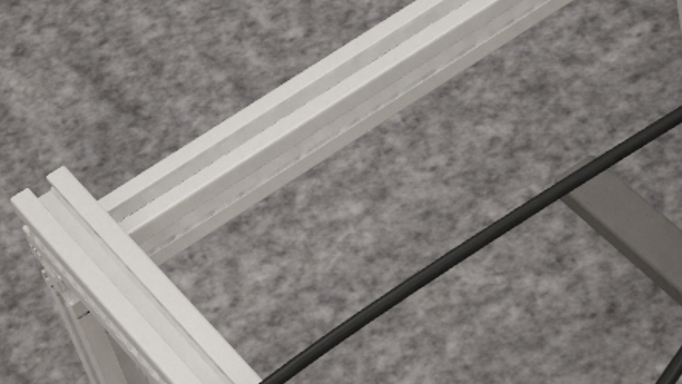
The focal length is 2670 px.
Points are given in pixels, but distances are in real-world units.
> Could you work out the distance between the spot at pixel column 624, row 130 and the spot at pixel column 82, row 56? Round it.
About 0.4 meters
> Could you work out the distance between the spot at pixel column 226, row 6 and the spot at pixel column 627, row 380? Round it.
About 0.4 meters
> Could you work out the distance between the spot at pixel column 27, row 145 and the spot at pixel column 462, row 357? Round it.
About 0.4 meters
